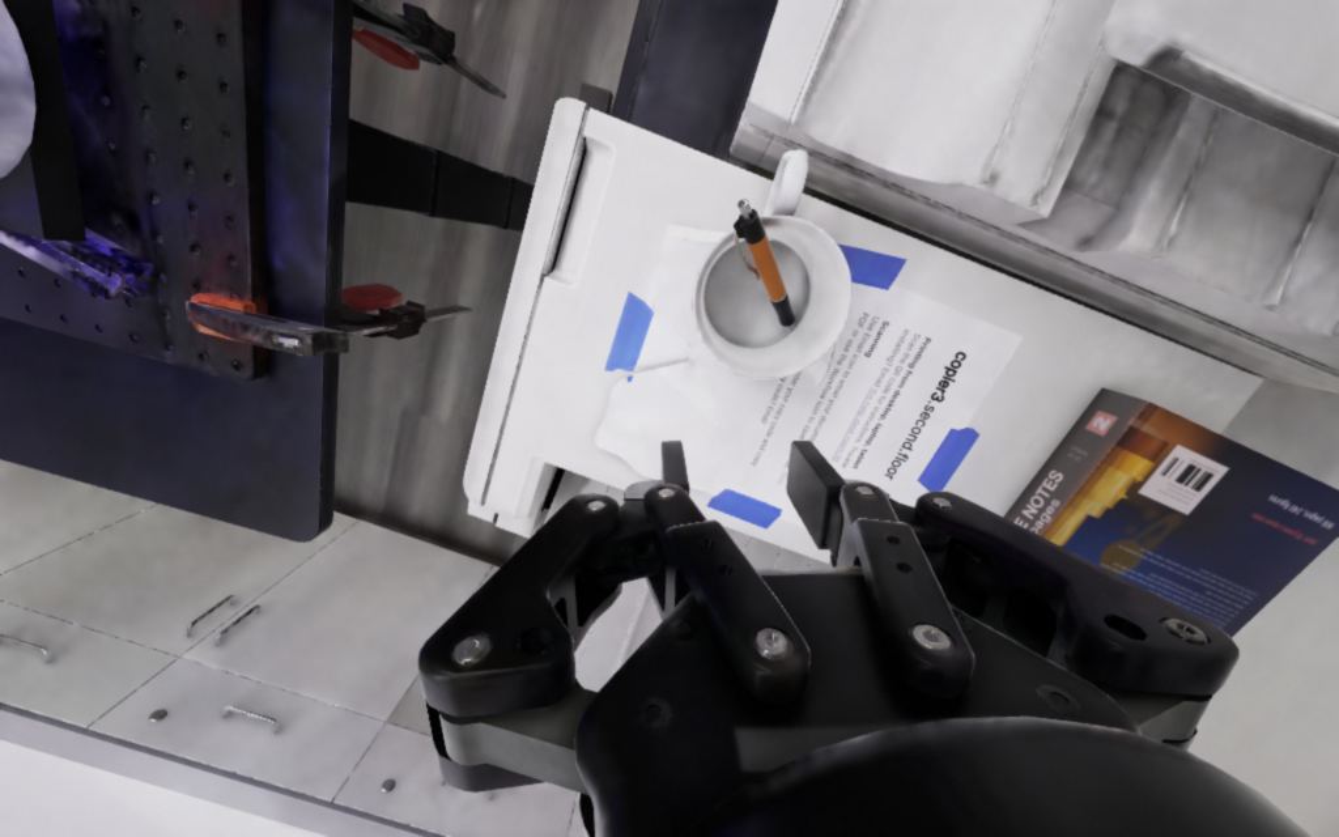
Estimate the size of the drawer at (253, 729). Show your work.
Actual size ≈ 45.7 cm
Edges: (132, 693), (360, 761)
Size in pixels = √((360 - 132)² + (761 - 693)²) = 238 px
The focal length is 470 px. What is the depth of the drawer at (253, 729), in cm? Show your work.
Depth = focal length × actual size / size in pixels = 470 × 45.7 / 238 = 90.2 cm
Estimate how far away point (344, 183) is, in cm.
32.0
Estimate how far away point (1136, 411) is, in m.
0.329
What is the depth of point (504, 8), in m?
1.139
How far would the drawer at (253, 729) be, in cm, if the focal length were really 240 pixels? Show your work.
Depth = focal length × actual size / size in pixels = 240 × 45.7 / 238 = 46.1 cm
